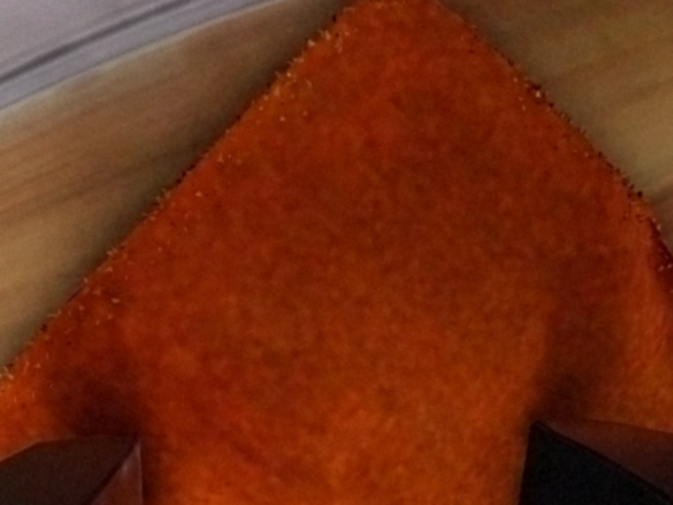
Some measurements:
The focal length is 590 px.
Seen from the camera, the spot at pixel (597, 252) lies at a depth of 7.1 centimeters.
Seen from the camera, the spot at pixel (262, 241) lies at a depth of 7.0 centimeters.
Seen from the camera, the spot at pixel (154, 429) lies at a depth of 6.9 centimeters.
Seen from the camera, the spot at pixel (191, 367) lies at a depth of 6.9 centimeters.
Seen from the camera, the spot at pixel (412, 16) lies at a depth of 7.1 centimeters.
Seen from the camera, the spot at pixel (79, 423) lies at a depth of 6.9 centimeters.
